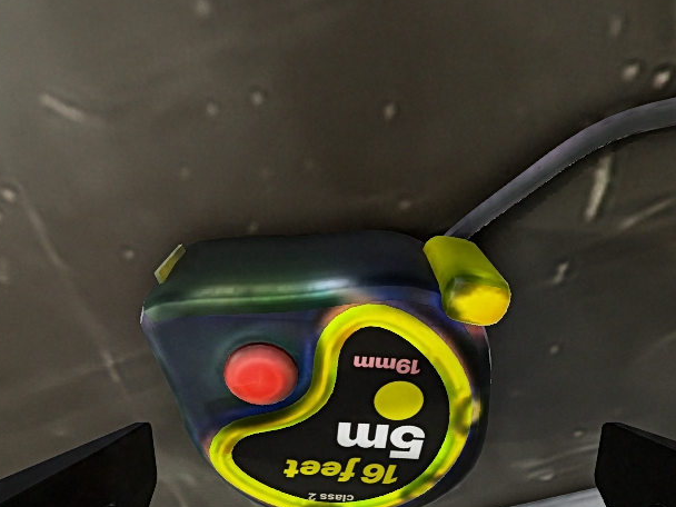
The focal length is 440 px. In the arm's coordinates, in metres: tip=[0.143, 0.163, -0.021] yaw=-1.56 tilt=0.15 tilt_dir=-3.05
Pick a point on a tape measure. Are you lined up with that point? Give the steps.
Tape measure: at (397, 416)
Going straight down, the gripper lands at: (372, 422)
Error right in the picture ≈ 0.005 m
Error up in the picture ≈ 0.002 m
Picture right, in the arm's axes = (cos(yaw), sin(yaw)) = (cos(-1.56), sin(-1.56)) = (0.011, -1.000)
Picture up, in the arm's axes = (-sin(yaw), cos(yaw)) = (1.000, 0.011)
Move = error right × picture right + error up × picture up = 0.005 × (0.011, -1.000) + 0.002 × (1.000, 0.011) = (0.002, -0.005) m
Target = tip + move = (0.143, 0.163) + (0.002, -0.005) = (0.145, 0.158) m
Distance to move = √(0.002² + (-0.005)²) = 0.005 m
Lined up (within 0.02 m)? 0.005 < 0.02, so yes
